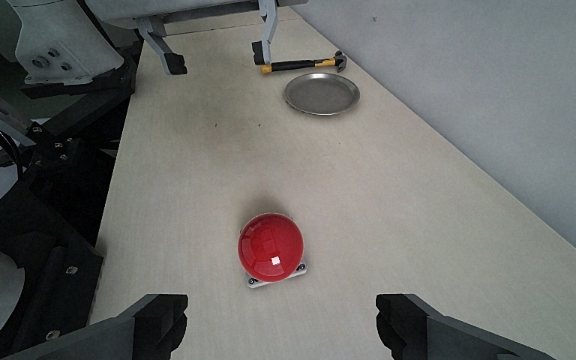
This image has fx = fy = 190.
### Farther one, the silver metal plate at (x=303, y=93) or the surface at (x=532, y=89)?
The silver metal plate at (x=303, y=93).

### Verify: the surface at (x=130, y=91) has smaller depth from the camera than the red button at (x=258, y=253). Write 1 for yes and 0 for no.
0

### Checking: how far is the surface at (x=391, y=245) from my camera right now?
297 mm.

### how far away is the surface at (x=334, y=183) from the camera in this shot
366 mm.

